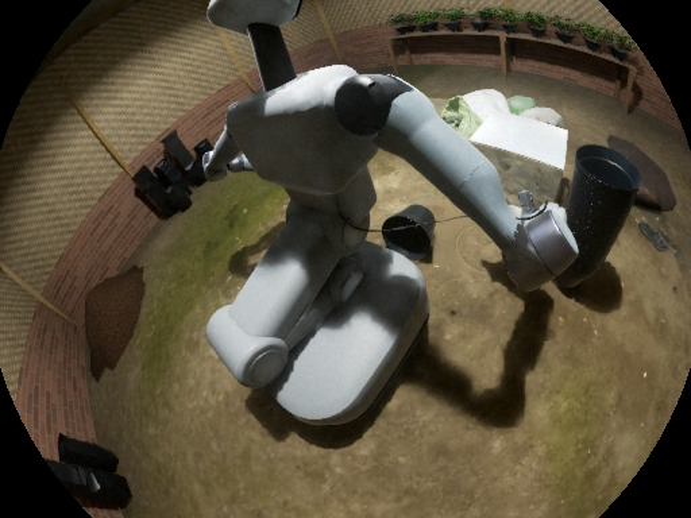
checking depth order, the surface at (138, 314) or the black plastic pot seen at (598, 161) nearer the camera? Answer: the black plastic pot seen at (598, 161)
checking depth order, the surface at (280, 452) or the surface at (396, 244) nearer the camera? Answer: the surface at (280, 452)
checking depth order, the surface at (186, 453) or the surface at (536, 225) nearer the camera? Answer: the surface at (536, 225)
